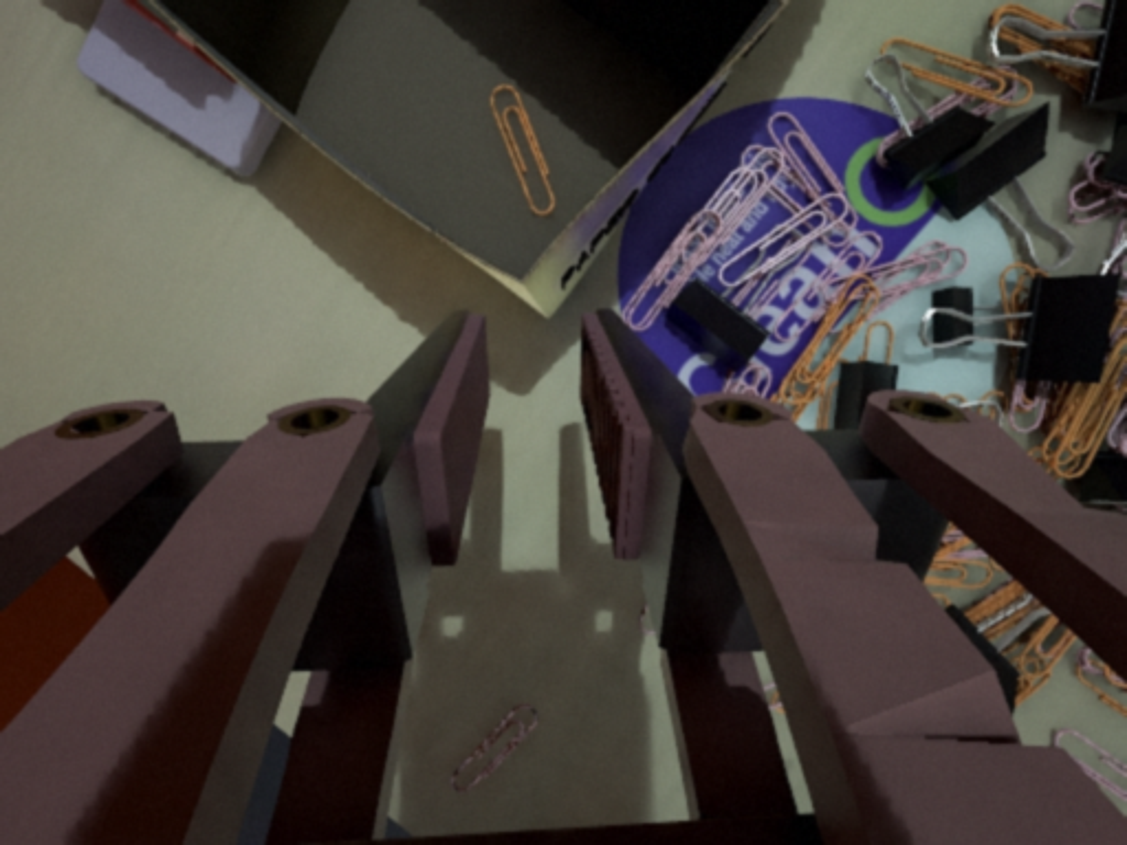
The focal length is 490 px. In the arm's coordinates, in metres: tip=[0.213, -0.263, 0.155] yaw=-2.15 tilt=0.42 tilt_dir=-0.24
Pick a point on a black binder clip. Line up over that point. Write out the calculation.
Black binder clip: pixel (978, 163)
Spot straight below the gripper: (564, 371)
Gap right in the image ≈ 0.131 m
Gap up in the image ≈ 0.062 m
Image right, in the arm's axes = (cos(yaw), sin(yaw)) = (cos(-2.15), sin(-2.15)) = (-0.547, -0.837)
Image up, in the arm's axes = (-sin(yaw), cos(yaw)) = (0.837, -0.547)
Move = gap right × image right + gap up × image up = 0.131 × (-0.547, -0.837) + 0.062 × (0.837, -0.547) = (-0.020, -0.144) m
Target = tip + move = (0.213, -0.263) + (-0.020, -0.144) = (0.193, -0.407) m
Distance to move = √((-0.020)² + (-0.144)²) = 0.145 m
Lined up before the move (within 0.02 m)? 0.145 ≥ 0.02, so no
